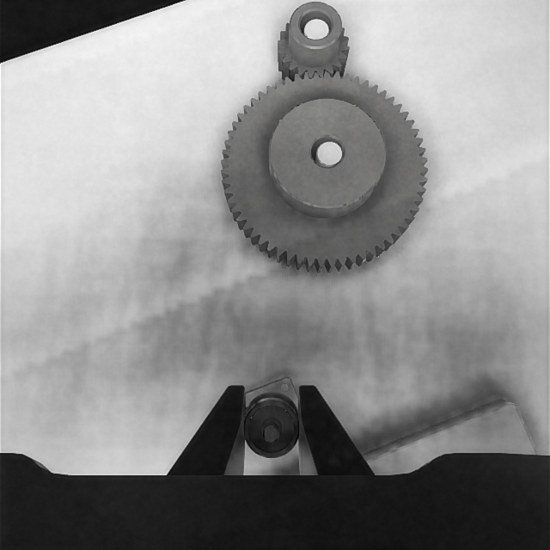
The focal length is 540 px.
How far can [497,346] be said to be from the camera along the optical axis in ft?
0.538

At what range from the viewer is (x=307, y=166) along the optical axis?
153mm

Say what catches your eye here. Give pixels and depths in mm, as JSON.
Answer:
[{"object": "dark grey stepped cylinder", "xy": [281, 420], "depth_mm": 130}, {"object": "small grey gear", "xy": [324, 58], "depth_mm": 166}, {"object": "large grey gear", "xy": [388, 192], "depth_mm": 163}]

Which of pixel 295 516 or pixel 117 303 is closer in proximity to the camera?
pixel 295 516

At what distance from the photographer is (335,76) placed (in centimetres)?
17.0

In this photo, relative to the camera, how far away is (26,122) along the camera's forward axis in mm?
178

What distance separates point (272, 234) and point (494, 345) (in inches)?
2.96

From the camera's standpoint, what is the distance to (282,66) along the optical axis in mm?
173

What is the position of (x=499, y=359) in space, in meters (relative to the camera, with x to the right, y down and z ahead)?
(0.068, 0.026, 0.163)

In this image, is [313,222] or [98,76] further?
[98,76]

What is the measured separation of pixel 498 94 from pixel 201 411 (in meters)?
0.140

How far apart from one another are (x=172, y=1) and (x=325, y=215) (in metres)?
0.103

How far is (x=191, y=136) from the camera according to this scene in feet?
0.581

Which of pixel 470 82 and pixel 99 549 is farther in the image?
pixel 470 82

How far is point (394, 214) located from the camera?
0.161 metres

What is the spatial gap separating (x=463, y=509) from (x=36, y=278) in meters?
0.168

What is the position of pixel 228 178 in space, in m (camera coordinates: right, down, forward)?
(-0.014, -0.029, 0.164)

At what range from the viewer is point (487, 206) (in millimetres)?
172
